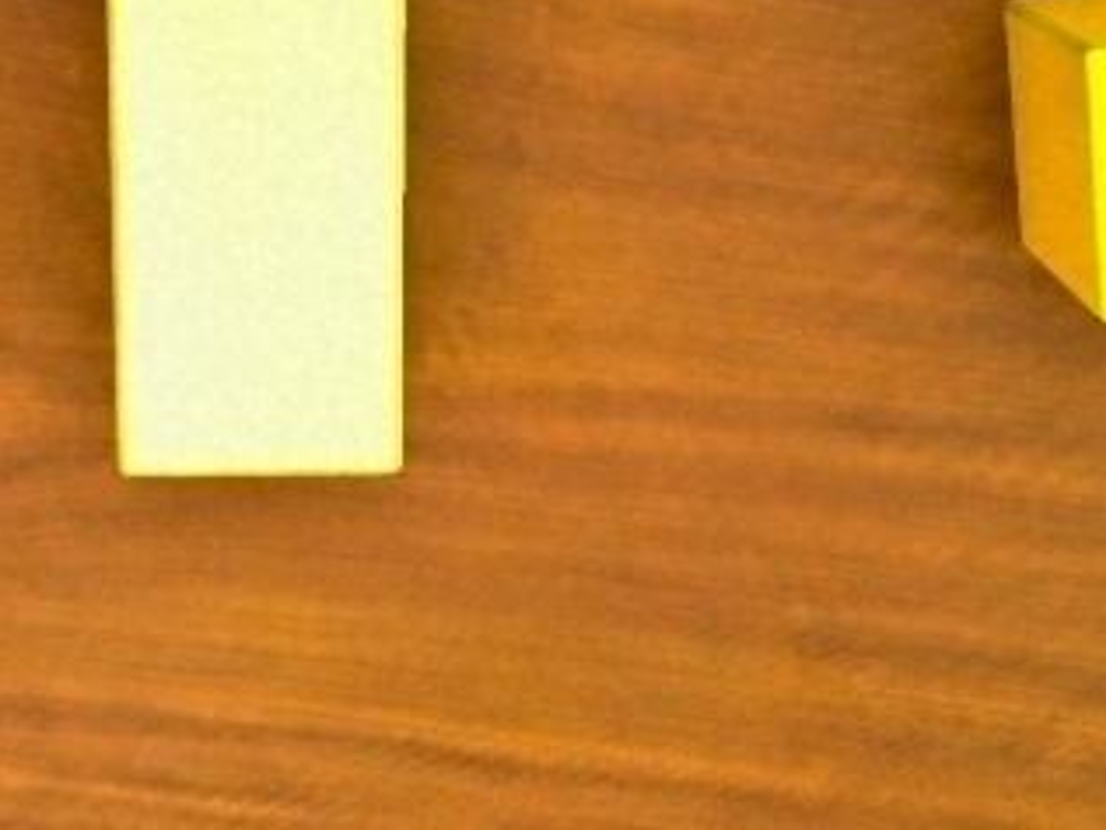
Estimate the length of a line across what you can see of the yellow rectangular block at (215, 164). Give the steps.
Real span ≈ 2.9 cm
Endpoints: (112, 164), (401, 164)
Span in pixels = 401 − 112 = 289 px
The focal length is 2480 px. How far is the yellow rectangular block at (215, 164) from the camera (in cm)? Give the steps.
Depth = focal length × real span / span in pixels = 2480 × 2.9 / 289 = 24.9 cm
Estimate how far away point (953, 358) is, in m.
0.288
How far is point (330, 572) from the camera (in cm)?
29.0
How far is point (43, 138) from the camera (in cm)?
27.4
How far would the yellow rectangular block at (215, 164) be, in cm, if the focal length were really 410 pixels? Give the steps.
Depth = focal length × real span / span in pixels = 410 × 2.9 / 289 = 4.1 cm
